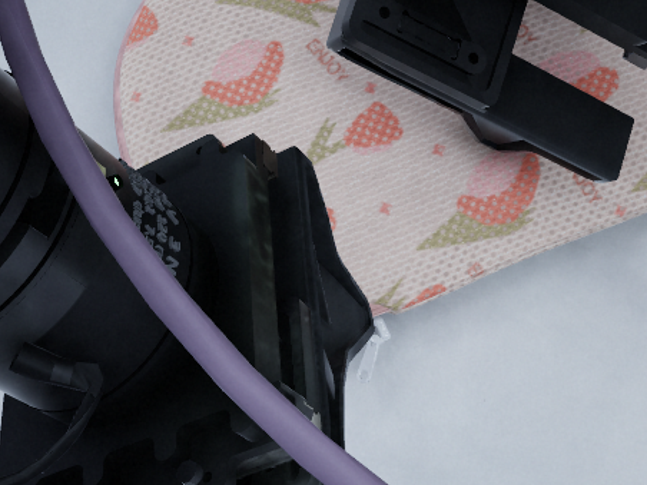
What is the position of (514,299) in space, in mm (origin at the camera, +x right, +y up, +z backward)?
(77, -23, -452)

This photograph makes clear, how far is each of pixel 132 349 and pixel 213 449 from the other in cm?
2.8

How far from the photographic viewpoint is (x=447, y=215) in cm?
42.3

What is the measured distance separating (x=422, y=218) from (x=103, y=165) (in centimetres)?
20.6

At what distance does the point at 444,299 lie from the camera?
1.491 ft

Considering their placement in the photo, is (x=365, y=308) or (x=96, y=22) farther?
(x=96, y=22)

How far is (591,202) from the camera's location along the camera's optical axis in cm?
42.6

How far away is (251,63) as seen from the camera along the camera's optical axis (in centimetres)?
43.9

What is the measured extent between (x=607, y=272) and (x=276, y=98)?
14.9 cm

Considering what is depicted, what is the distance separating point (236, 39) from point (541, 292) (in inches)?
6.18

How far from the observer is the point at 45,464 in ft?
0.727

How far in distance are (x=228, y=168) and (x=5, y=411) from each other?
80 mm

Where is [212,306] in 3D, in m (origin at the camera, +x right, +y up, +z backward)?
(-0.025, -0.014, -0.253)

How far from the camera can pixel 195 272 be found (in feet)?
0.820

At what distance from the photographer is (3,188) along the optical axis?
0.680ft

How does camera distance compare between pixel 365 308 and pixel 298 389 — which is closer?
pixel 298 389

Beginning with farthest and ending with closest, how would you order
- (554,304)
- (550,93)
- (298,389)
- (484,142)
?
(554,304) > (484,142) > (550,93) > (298,389)

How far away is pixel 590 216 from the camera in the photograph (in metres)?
0.427

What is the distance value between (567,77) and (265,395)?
0.288m

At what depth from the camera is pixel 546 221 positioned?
42.6 cm

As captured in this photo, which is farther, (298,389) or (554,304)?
(554,304)

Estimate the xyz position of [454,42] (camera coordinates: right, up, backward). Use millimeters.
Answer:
(37, 57, -321)

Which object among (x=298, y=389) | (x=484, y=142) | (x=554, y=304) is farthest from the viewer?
(x=554, y=304)
